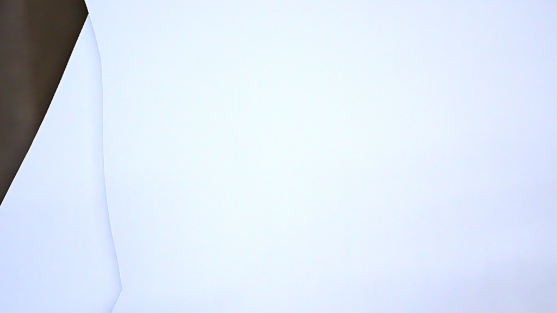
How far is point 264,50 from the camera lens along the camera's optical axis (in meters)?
0.196

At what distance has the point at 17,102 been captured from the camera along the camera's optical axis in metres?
0.213

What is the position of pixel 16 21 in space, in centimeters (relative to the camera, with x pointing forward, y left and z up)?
(21.5, 10.3, 5.3)

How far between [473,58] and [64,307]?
17.0 cm

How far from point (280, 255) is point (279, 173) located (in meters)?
0.028

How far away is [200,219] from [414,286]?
3.06 inches

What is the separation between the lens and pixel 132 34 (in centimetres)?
19.8

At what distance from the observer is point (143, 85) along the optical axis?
0.645ft

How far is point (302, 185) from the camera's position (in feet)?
0.629

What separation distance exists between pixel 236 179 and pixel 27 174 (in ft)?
0.253

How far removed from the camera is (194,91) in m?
0.196

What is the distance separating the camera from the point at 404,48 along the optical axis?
19.3 cm

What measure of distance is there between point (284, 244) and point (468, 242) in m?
0.064

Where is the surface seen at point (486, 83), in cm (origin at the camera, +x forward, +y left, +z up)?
(19.2, -7.3, 2.5)

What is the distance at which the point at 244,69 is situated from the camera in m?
0.195

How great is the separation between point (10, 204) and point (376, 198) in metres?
0.132

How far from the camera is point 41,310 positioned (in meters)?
0.195

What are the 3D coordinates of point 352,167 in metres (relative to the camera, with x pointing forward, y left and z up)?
(0.191, -0.026, -0.004)
